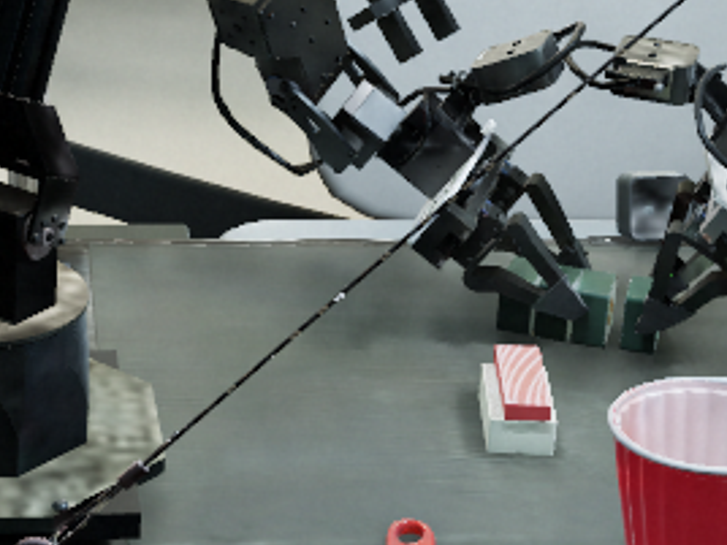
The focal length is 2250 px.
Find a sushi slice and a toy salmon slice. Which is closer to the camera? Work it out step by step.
Sushi slice: at (592, 326), depth ≈ 138.8 cm
Toy salmon slice: at (519, 397), depth ≈ 125.3 cm
Depths: 125.3 < 138.8
Answer: toy salmon slice
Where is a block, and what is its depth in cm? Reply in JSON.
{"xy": [535, 435], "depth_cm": 125.4}
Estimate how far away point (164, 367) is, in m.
1.33
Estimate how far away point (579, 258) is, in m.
1.42
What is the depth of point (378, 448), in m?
1.26
